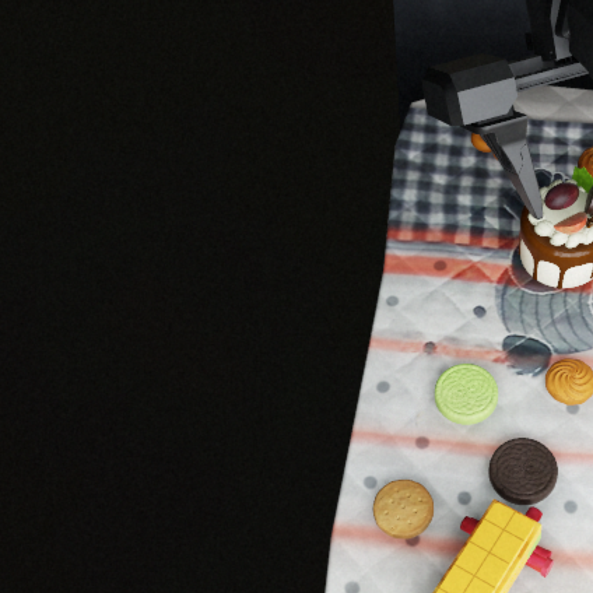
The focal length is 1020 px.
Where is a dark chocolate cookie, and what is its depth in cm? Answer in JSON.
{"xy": [533, 476], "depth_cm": 63.1}
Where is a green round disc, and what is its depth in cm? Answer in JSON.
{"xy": [473, 402], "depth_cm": 65.8}
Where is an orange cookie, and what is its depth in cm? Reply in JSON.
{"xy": [567, 381], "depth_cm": 66.2}
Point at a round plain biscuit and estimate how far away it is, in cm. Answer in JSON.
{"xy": [395, 518], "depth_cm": 62.2}
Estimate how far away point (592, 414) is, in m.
0.663
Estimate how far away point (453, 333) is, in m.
0.696
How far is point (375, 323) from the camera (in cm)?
70.2
